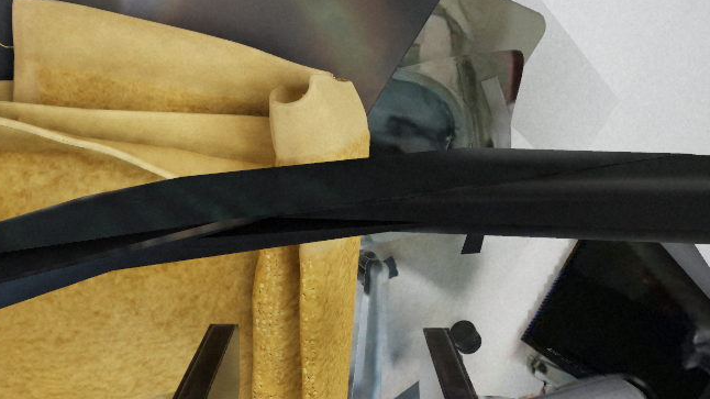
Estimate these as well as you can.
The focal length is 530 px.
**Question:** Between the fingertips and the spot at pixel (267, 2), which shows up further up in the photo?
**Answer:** The spot at pixel (267, 2) is further up in the photo.

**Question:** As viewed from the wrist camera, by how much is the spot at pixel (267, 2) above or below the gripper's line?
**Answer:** Jog 0.097 m up.

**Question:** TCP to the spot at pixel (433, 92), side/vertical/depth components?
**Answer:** Estimate: 0.101 m right, 0.044 m up and 0.430 m forward.

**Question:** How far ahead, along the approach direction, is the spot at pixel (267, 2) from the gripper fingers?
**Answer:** About 0.052 m along the axis.

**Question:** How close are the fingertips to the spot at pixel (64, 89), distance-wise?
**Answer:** The spot at pixel (64, 89) is 0.104 m away.

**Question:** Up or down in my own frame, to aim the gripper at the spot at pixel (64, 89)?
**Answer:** In the gripper frame, the vertical direction toward the spot at pixel (64, 89) is up.

